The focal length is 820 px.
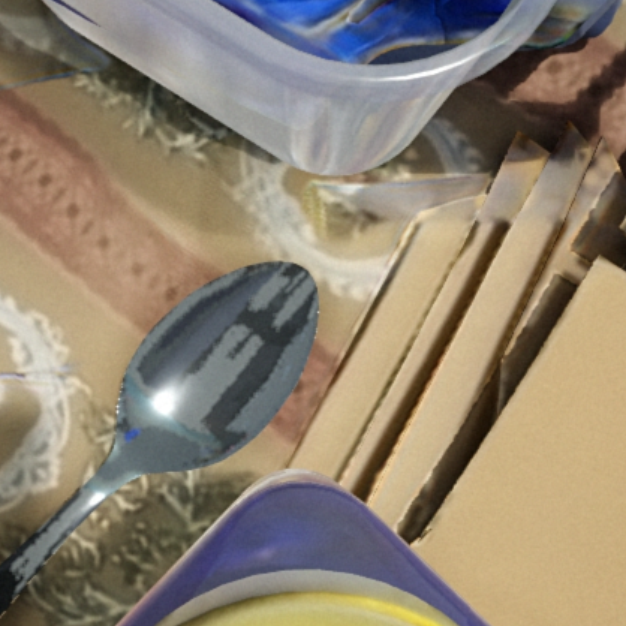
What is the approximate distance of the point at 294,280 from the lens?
0.21m

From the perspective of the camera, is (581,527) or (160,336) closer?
(581,527)

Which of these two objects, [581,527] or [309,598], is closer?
[309,598]

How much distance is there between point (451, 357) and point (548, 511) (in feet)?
0.15

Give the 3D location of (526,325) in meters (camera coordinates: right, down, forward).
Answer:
(0.054, 0.003, 0.211)

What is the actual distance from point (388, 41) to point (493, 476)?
10.0cm

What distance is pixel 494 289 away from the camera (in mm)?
215

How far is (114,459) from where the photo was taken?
0.670 feet

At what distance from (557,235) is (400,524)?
3.33 inches

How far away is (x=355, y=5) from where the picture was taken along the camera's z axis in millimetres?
189

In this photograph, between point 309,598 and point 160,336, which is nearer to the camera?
point 309,598

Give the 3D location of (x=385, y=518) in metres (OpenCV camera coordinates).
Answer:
(0.018, 0.052, 0.205)

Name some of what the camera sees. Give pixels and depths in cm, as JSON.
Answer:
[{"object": "silver metal spoon", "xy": [168, 406], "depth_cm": 21.5}]

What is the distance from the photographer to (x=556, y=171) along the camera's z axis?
220mm

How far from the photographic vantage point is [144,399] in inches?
8.38

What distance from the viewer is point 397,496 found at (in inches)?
8.10

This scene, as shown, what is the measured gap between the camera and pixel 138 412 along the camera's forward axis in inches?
8.33
